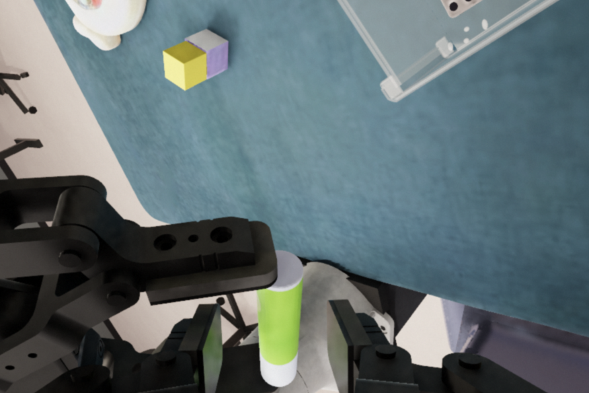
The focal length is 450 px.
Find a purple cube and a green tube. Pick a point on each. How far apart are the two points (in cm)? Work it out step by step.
Purple cube: pixel (206, 38), depth ≈ 52.1 cm
Green tube: pixel (272, 340), depth ≈ 15.3 cm
Difference in the image plane ≈ 25.9 cm
Depth difference = 52.1 - 15.3 = 36.8 cm
Total distance = √(difference in the image plane² + depth difference²) = √(25.9² + 36.8²) = 45.0 cm
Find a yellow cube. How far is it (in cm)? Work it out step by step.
Location: (181, 68)
Opposite edges: (183, 41), (187, 89)
Size in pixels = √((187 - 183)² + (89 - 41)²) = 48 px
Actual size ≈ 5.4 cm
Distance from the camera = focal length · actual size / size in pixels = 450 · 5.4 / 48 = 50.6 cm
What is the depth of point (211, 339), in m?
0.134
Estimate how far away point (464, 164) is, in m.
0.405
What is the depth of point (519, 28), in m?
0.317
